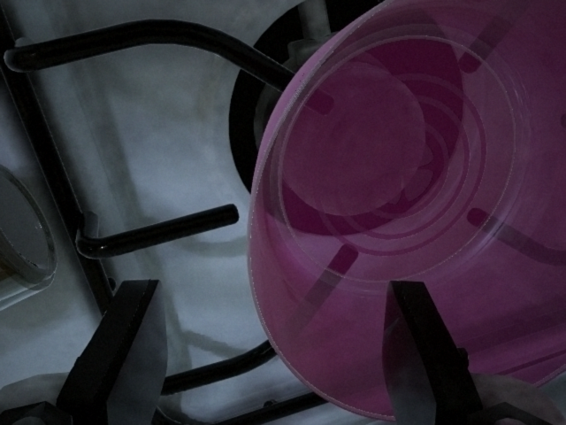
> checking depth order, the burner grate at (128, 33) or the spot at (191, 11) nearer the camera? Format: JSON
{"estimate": "burner grate at (128, 33)"}
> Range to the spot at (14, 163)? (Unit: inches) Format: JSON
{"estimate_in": 6.8}
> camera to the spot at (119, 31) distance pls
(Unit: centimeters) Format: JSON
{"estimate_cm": 14.1}
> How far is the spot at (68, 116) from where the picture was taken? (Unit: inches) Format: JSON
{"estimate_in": 7.3}
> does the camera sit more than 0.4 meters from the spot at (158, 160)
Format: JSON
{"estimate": false}
